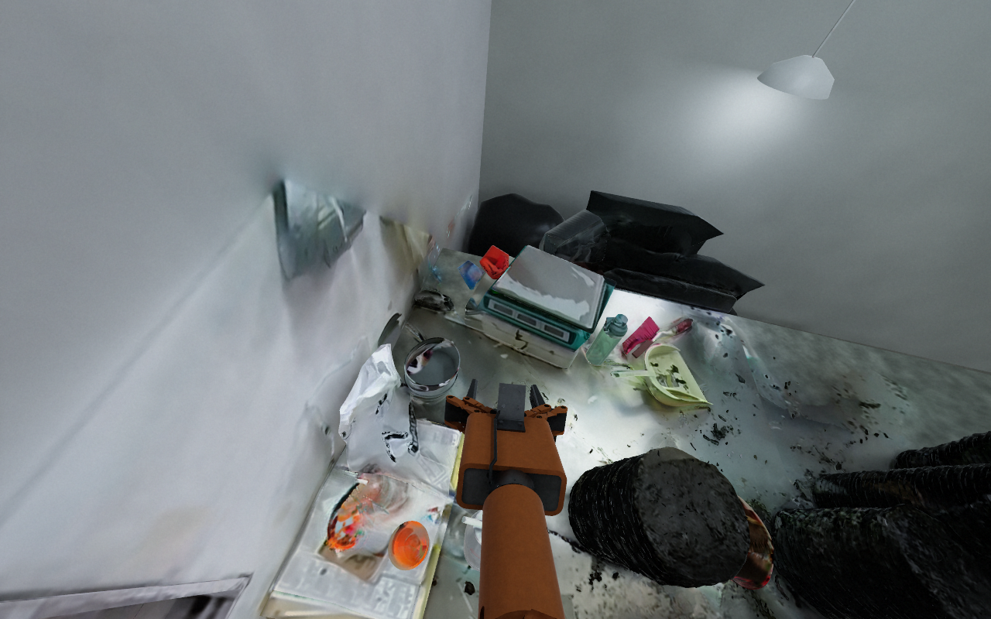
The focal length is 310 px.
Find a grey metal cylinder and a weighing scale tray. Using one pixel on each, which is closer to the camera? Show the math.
Grey metal cylinder: pixel (429, 381), depth: about 91.1 cm
Weighing scale tray: pixel (529, 282), depth: about 100.3 cm
Depths: 91.1 < 100.3
Closer to the camera: grey metal cylinder
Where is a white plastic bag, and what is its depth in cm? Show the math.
Position in the image: (386, 436)
Edge pixels: (346, 453), (416, 420)
Apparent size = sqrt((416 - 346)^2 + (453 - 420)^2) = 77 px
Actual size: about 19.6 cm
Distance = focal length * actual size / apparent size = 310 * 19.6 / 77 = 78.9 cm
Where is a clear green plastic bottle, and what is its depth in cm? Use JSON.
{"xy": [608, 345], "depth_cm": 100.7}
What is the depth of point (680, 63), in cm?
130.6
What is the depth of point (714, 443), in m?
0.981
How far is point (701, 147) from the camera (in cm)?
152.1
